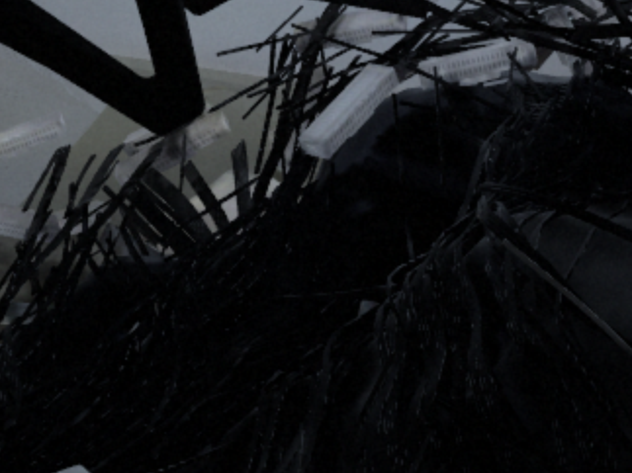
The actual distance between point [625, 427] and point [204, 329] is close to 15.0 centimetres.
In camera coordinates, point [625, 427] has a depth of 37.0 centimetres.
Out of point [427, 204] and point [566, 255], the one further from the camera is point [427, 204].
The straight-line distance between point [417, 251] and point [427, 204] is 1.1 centimetres.
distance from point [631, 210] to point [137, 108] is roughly 15.6 centimetres
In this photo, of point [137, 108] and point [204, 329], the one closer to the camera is point [204, 329].
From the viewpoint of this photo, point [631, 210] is 47.5 centimetres away.
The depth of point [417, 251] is 53.8 centimetres.
